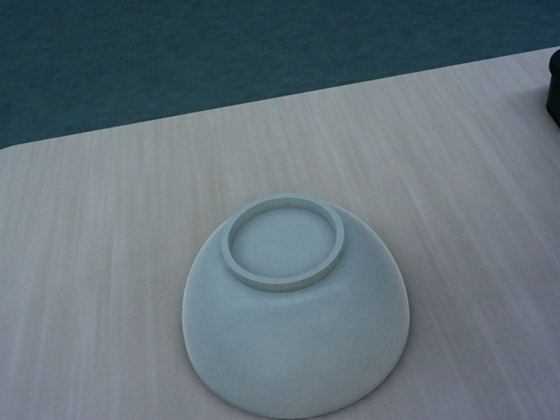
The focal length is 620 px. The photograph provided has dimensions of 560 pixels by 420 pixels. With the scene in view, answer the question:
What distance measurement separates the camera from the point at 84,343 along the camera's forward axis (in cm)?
31.4

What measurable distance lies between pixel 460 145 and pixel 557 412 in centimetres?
18.0

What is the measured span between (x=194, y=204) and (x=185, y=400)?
0.130 m

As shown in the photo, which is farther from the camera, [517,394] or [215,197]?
[215,197]

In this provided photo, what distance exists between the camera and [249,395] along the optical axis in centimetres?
26.7

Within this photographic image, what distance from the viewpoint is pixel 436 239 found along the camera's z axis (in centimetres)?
33.5

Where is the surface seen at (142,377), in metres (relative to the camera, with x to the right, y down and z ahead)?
(-0.065, 0.080, 0.295)

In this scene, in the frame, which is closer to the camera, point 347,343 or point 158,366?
point 347,343

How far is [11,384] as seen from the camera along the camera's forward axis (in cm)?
30.1

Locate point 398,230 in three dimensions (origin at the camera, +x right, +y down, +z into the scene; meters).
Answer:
(0.066, 0.011, 0.343)

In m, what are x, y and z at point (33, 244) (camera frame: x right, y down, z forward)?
(-0.147, 0.021, 0.370)

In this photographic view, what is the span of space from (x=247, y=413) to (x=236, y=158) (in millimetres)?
180

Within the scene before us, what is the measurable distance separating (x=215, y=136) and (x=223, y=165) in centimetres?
3.3

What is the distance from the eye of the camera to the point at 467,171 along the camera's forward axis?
37.1 cm

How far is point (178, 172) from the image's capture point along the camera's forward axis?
0.403 m

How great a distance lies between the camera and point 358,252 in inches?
10.65

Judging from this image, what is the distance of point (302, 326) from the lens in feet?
0.830

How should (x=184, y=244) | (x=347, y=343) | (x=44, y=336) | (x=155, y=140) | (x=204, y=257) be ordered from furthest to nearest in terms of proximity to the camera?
(x=155, y=140) > (x=184, y=244) > (x=44, y=336) > (x=204, y=257) > (x=347, y=343)

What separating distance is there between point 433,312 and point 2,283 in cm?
23.6

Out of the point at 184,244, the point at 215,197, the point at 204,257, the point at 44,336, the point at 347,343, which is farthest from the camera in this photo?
the point at 215,197

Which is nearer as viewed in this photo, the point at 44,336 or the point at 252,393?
the point at 252,393

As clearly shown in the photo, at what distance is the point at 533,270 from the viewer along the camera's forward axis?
0.313m

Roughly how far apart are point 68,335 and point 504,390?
21.1 centimetres
